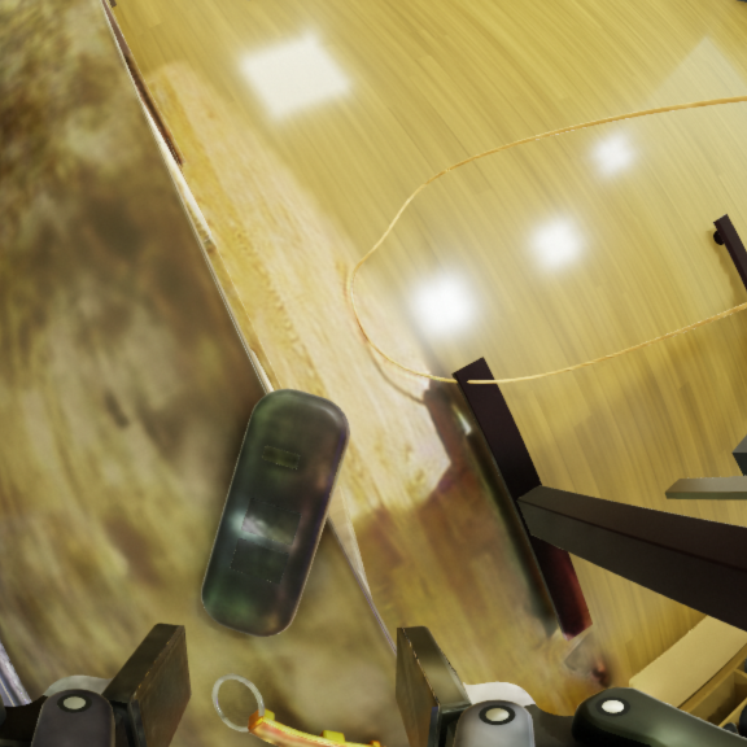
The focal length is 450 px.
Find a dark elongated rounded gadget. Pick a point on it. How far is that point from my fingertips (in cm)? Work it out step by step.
Where the fingertips would meet: pixel (292, 655), depth ≈ 9.7 cm
Dark elongated rounded gadget: pixel (266, 575), depth ≈ 14.7 cm
Forward = object depth − fingertip depth = 14.7 − 9.7 = 5.0 cm
Right of the fingertips ≈ -1.1 cm
Down from the fingertips ≈ 0.0 cm
Straight-line distance = √(forward² + right² + down²) = √(5.0² + (-1.1)² + 0.0²) = 5.1 cm
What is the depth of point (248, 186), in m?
1.00
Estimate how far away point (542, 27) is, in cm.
105.0
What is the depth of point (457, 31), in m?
1.05
